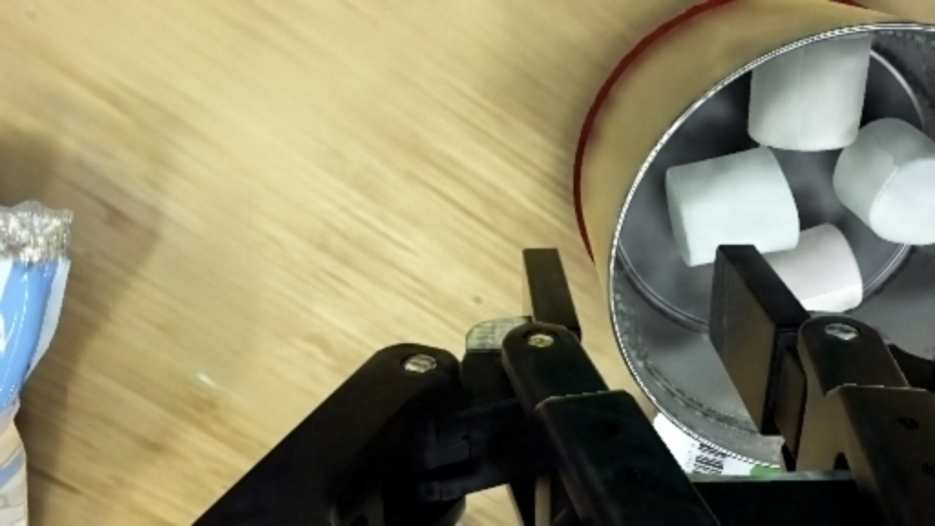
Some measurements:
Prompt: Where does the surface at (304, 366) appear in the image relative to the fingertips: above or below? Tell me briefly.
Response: In the image, the surface at (304, 366) is below the fingertips.

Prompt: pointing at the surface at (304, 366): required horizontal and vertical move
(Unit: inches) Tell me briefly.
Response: You'd go 3.8 inches to the left and 3.3 inches down.

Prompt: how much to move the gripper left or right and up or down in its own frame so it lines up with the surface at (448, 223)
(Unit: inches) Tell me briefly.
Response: You'd move 1.6 inches to the left and 1.1 inches down.

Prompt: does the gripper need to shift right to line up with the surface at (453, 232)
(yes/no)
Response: No

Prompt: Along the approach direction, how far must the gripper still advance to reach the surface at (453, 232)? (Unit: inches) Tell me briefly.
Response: It's 4.4 inches.

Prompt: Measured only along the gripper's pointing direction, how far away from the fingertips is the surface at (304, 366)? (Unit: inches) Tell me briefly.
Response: Approx. 4.4 inches.

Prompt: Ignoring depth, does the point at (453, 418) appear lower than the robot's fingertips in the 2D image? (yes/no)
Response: Yes.

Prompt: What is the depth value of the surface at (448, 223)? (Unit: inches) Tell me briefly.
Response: Depth: 11.3 inches.

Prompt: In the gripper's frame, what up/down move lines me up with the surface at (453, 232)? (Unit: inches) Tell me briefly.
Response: The gripper should go 1.2 inches down.

